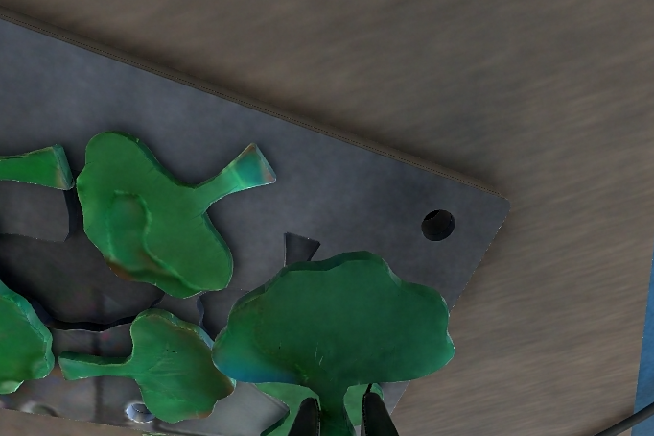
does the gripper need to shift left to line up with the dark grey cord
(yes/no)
no
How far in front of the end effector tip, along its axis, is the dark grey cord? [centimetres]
5.9
